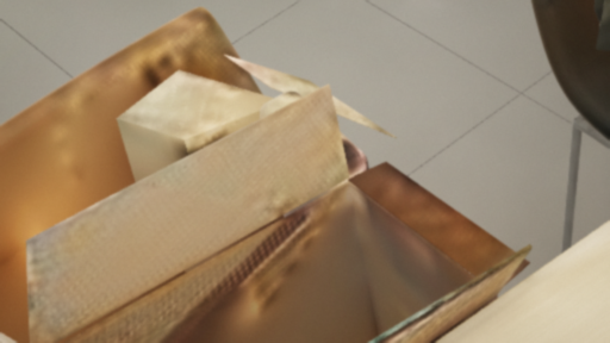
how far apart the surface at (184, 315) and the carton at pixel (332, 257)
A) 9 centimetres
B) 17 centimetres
B
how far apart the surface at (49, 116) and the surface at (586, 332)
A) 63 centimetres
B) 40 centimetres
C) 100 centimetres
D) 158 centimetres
A
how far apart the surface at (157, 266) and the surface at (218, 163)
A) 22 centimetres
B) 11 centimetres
B
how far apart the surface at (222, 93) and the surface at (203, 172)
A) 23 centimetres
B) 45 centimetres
A
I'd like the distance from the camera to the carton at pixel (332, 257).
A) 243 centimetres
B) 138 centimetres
B
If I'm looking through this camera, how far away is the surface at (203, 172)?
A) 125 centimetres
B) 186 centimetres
A
